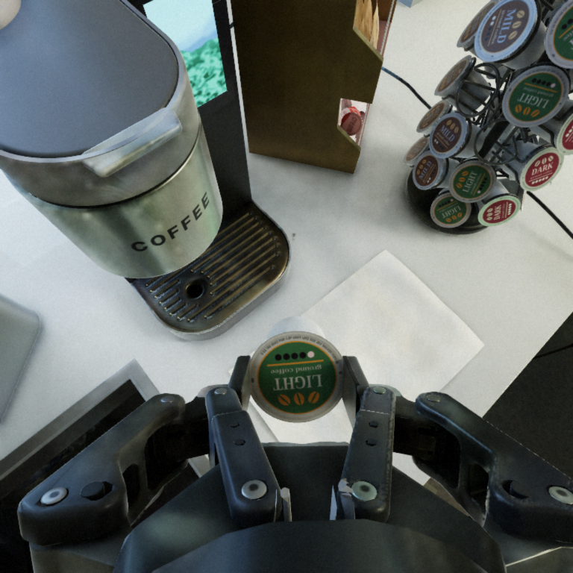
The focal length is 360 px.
Query: Given the coffee pod at (314, 365) and the black pod rack at (419, 200), return the one farther from the camera.
Result: the black pod rack
Query: Looking at this photo, what's the depth of the spot at pixel (200, 63) in mm?
Result: 302 mm
Query: Depth reading at the spot at pixel (44, 134) in mm?
Result: 175 mm
Query: Work out how far the black pod rack at (419, 200) is from the coffee pod at (314, 365). I need it in mm.
Result: 437 mm
